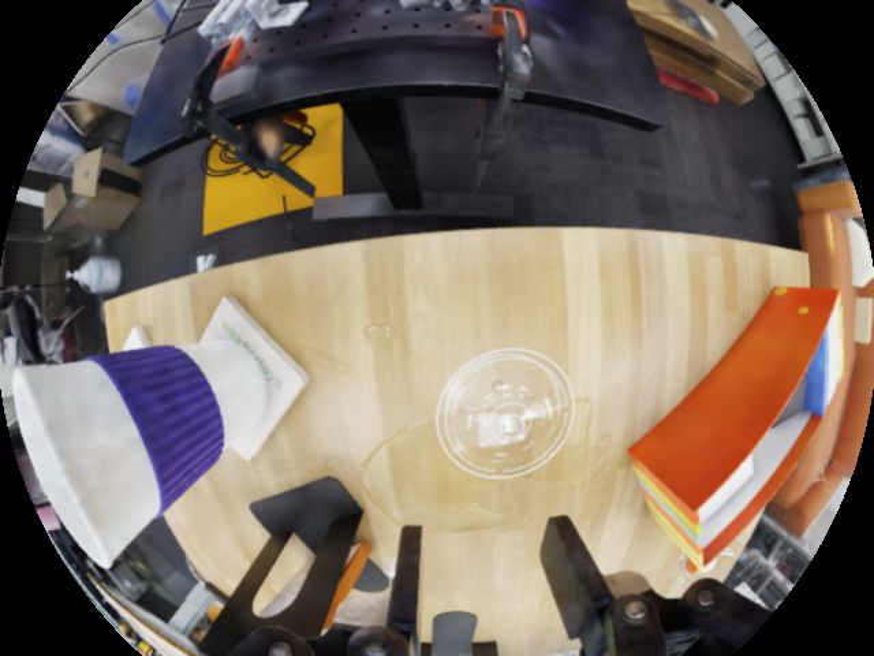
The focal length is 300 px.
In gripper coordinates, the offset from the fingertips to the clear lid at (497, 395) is 2.2 cm right, 1.5 cm up and 10.4 cm forward.
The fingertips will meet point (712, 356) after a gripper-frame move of 23.5 cm right, 3.0 cm up and 11.8 cm forward.
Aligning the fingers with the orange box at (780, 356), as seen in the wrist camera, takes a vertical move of 4.0 cm up.
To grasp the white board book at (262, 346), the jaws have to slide left.
